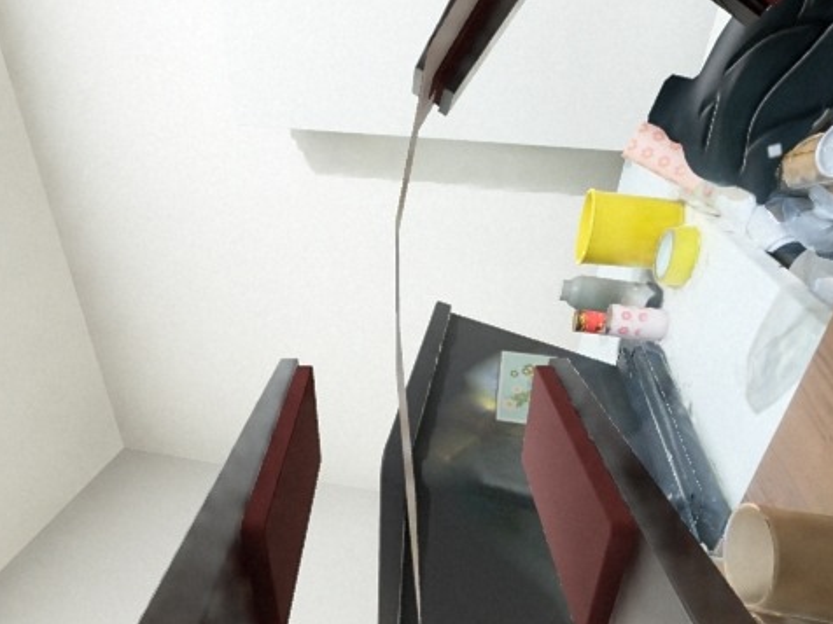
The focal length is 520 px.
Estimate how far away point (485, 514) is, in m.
0.65
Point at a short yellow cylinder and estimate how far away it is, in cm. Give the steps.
Pixel: (671, 250)
Opposite edges: (668, 286), (683, 225)
Size in the image = sqrt((683 - 668)**2 + (286 - 225)**2) = 63 px
Actual size ~ 10.2 cm
Depth = focal length * actual size / size in the image = 520 * 10.2 / 63 = 84.2 cm
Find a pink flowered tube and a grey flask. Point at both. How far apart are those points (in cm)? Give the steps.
Pink flowered tube: pixel (637, 320), depth ~ 95.1 cm
Grey flask: pixel (606, 294), depth ~ 101.3 cm
Offset in the image plane ~ 6.5 cm
Depth offset = 101.3 - 95.1 = 6.2 cm
Distance = sqrt(offset in the image plane**2 + depth offset**2) = sqrt(6.5**2 + 6.2**2) = 9.0 cm
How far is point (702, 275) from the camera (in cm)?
82.1
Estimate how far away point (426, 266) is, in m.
1.91
